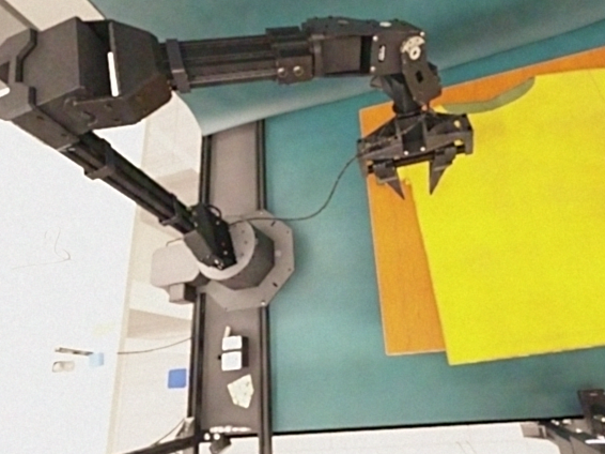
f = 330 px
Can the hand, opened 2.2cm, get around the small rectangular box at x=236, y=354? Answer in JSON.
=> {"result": false}
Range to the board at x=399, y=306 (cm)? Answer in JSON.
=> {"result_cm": 49.9}
